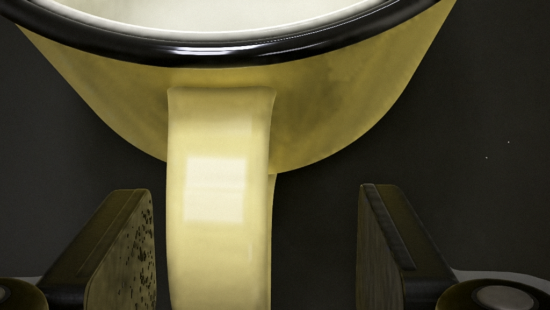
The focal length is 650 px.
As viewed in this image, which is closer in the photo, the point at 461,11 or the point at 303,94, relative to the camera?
the point at 303,94

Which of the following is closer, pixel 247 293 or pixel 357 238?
pixel 247 293

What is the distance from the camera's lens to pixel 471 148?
0.525 feet

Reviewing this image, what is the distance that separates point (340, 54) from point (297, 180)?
76mm

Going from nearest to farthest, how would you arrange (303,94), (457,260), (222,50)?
(222,50)
(303,94)
(457,260)

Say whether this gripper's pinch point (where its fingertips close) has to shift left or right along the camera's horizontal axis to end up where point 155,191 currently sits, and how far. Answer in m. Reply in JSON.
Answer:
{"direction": "left", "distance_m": 0.026}

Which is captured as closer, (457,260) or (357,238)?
(357,238)

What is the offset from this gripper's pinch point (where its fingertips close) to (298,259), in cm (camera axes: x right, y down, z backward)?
(0.9, 0.9, -4.7)

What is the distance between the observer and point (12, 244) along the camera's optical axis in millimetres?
154

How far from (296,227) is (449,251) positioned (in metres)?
0.037

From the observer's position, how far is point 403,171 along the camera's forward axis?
6.24 inches

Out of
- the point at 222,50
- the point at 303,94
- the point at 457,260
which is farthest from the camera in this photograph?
the point at 457,260

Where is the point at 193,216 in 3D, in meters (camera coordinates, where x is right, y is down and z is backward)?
(-0.010, 0.008, -0.080)

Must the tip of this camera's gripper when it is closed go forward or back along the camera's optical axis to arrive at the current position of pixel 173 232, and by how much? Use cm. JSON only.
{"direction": "back", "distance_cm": 2.5}

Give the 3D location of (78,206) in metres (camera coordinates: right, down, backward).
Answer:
(-0.047, 0.012, -0.156)

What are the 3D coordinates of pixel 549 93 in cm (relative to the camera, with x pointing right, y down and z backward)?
(6.9, -1.5, -16.4)

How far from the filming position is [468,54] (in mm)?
167

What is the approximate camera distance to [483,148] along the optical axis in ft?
0.525

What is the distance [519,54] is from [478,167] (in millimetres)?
33

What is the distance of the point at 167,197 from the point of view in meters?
0.082

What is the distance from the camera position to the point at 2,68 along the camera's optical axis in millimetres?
166

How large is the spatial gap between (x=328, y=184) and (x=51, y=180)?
0.221 ft

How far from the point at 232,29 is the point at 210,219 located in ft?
0.303

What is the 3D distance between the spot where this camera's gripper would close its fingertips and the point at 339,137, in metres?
0.035

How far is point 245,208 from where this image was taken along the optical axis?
80 millimetres

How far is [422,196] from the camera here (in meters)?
0.157

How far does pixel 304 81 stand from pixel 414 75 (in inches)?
3.23
